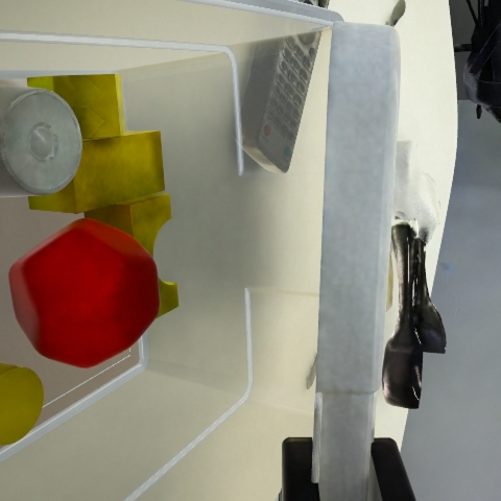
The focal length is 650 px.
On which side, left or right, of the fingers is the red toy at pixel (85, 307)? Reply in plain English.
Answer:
Horizontally, the red toy at pixel (85, 307) is offset from the gripper to the left.
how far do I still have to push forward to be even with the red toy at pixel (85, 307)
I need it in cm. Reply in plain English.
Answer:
Projected onto the approach axis, the distance from the fingertips to the red toy at pixel (85, 307) comes to 9.5 centimetres.
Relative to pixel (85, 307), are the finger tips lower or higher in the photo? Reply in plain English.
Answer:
The finger tips are lower in the photo.
